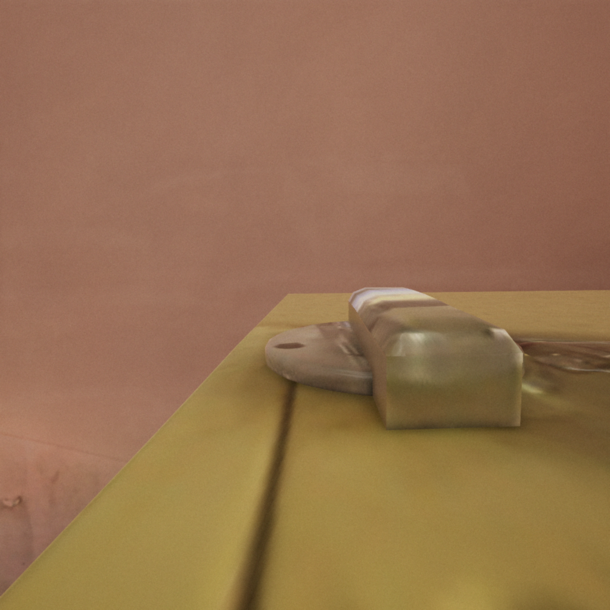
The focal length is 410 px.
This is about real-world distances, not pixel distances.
Operator: I'd like to know the distance between pixel <472, 372> and pixel <512, 387>. A rough figure will do. Say it as you would aloud.
Robot: One centimetre.
Operator: How far is pixel <462, 395> from me, looking through this camera? A rough figure will do. Say it as you would aloud.
Robot: Eight centimetres.
Operator: How far does pixel <299, 362> lie from the point of view of this shot? A rough figure will do. Say it as you would aloud.
Robot: Eleven centimetres.
Operator: Pixel <376, 316> is how far from the camera? A rough figure will do. Say it as you would aloud.
Robot: Ten centimetres.
Operator: Find the distance between pixel <512, 387> and the camera. A rough figure will do. Say it as you would aloud.
Robot: Eight centimetres.
Operator: Taking depth into account, what's the distance between pixel <462, 395> and pixel <376, 316>? A rough figure will do. Say it as you would aloud.
Robot: Three centimetres.
Operator: From the camera, how far is pixel <381, 356>? A rough figure will do. Say it as you would aloud.
Robot: Nine centimetres.
